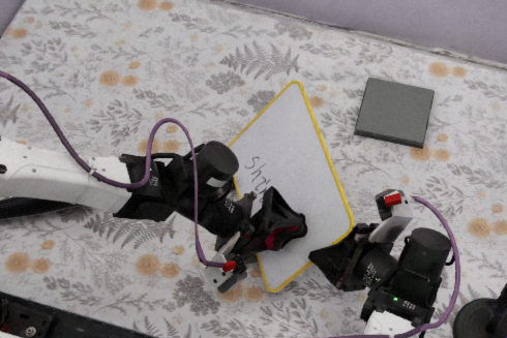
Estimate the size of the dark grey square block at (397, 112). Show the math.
Physical span ≈ 13.0 cm
Opposite edges: (361, 105), (429, 119)
Apparent span = √((429 − 361)² + (119 − 105)²) = 69 px
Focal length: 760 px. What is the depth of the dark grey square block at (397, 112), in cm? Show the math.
Distance = focal length × physical span ÷ apparent span = 760 × 13.0 ÷ 69 = 143.2 cm
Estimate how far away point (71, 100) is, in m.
1.44
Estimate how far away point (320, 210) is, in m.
1.18
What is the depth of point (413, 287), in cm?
100.8
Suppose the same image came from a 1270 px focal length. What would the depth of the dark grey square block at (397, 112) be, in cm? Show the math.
Distance = focal length × physical span ÷ apparent span = 1270 × 13.0 ÷ 69 = 239.3 cm
